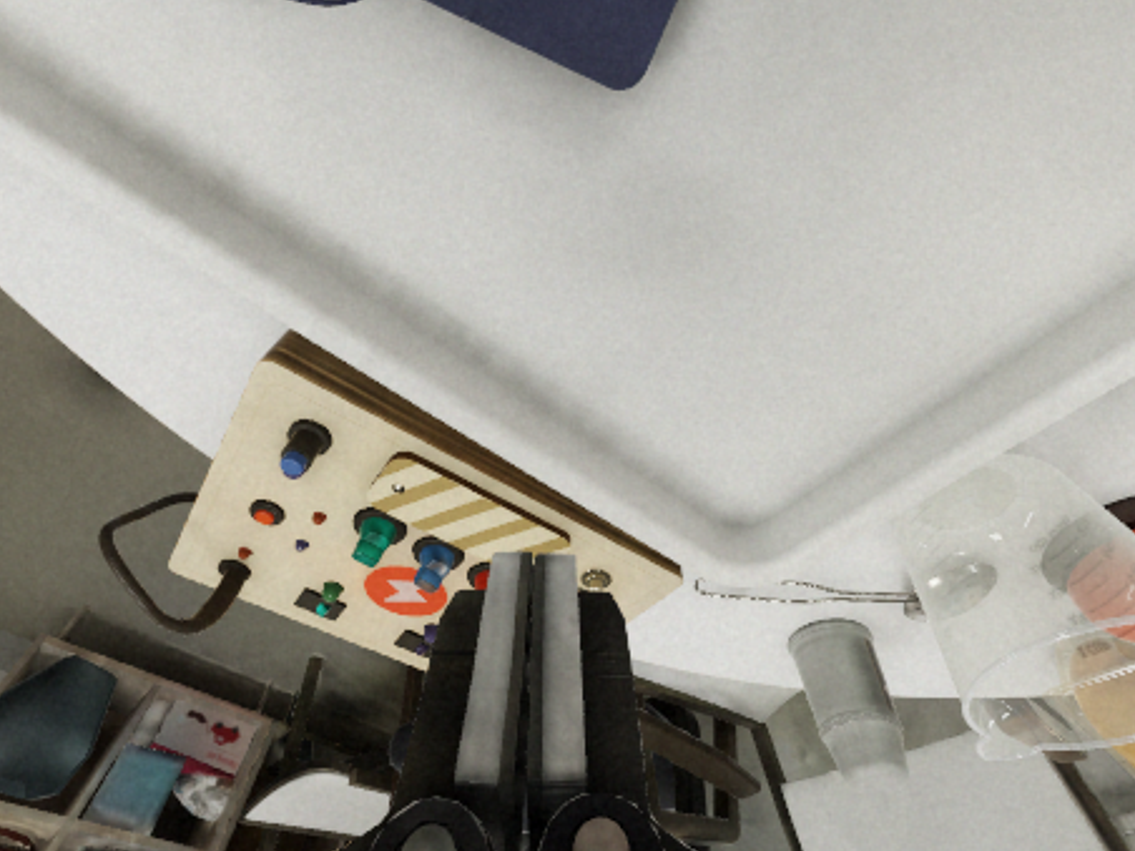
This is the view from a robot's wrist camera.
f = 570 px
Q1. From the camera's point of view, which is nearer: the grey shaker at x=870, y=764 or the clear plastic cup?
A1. The closer one is the clear plastic cup.

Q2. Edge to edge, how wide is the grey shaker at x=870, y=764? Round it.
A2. That'd be about 0.04 meters.

